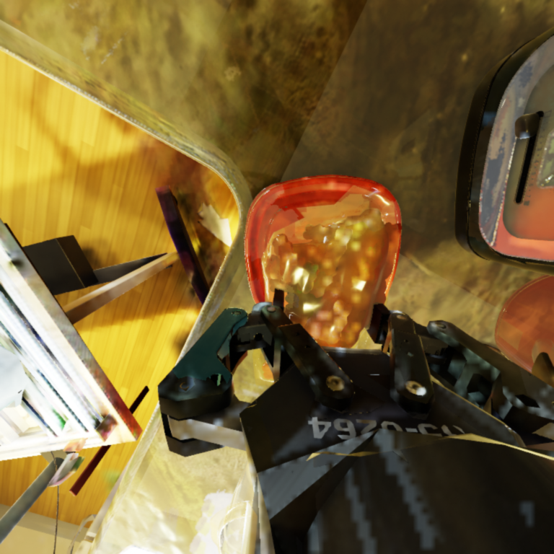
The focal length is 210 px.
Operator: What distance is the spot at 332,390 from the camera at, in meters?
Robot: Approx. 0.066 meters
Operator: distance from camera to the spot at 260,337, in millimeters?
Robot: Approx. 120 millimeters
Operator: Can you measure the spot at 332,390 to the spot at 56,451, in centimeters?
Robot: Approx. 83.1 centimeters
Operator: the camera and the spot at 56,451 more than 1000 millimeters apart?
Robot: No
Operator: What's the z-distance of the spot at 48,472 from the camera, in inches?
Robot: Approx. 20.1 inches
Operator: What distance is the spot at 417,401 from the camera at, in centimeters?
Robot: Approx. 6.5 centimeters
